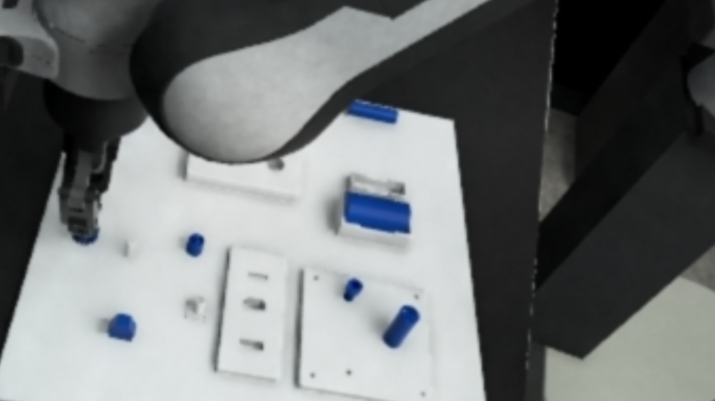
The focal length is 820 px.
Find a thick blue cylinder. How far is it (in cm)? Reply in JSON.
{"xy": [359, 211], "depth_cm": 72.8}
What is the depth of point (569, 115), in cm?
215.7
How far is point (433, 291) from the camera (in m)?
0.727
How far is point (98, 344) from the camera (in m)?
0.631
